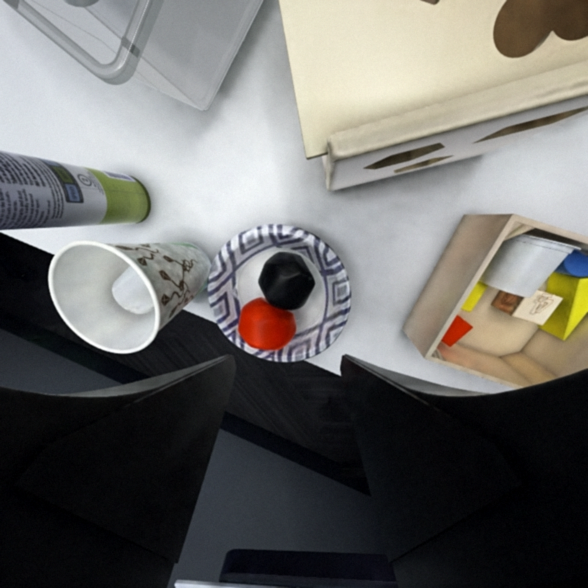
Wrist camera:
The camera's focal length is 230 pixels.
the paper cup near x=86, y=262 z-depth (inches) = 7.4
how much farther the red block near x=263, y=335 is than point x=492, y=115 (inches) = 5.2
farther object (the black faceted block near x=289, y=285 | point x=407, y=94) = black faceted block near x=289, y=285
